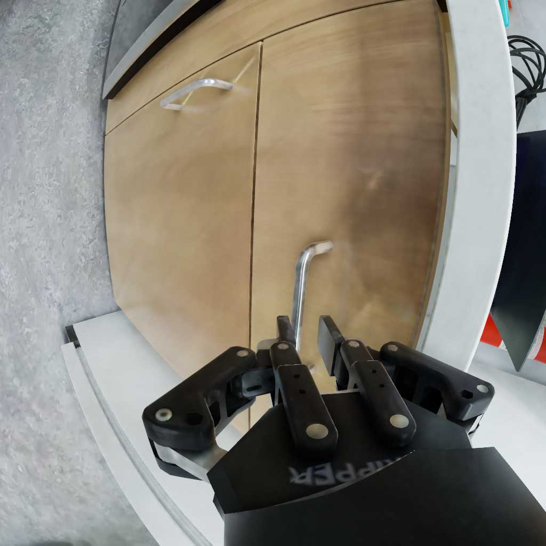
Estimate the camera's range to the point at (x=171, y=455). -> 72 millimetres
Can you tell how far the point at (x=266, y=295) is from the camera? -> 242 millimetres
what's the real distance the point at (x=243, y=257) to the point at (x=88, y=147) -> 704 millimetres
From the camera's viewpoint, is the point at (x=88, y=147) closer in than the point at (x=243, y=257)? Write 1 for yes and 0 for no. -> 0
